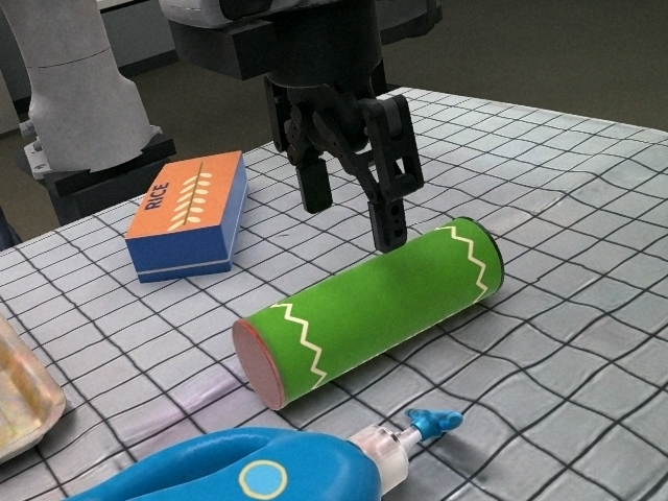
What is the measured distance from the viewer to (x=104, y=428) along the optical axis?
55.9 centimetres

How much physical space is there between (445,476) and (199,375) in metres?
0.217

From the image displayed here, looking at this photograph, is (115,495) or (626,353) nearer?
(115,495)

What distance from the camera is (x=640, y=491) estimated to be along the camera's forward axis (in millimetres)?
437

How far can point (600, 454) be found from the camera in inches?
18.16

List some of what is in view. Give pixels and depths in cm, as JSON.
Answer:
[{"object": "green chips can", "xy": [321, 350], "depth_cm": 53.2}]

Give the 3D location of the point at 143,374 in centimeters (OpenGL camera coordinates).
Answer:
(-15.0, -9.7, -61.8)

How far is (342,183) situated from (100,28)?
1.274 ft

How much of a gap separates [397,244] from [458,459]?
0.462 feet

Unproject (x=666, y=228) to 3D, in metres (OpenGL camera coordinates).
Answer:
(0.289, 0.020, -0.685)

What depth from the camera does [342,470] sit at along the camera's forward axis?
0.412 meters

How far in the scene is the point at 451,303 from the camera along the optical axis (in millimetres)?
584

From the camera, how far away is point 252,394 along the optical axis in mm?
575

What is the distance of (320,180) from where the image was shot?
57.9 cm

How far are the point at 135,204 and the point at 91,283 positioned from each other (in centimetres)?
18.4

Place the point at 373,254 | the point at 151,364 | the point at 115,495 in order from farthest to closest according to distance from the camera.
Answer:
the point at 373,254
the point at 151,364
the point at 115,495

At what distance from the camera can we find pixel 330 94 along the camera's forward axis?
48.6cm

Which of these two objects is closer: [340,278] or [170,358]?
[340,278]
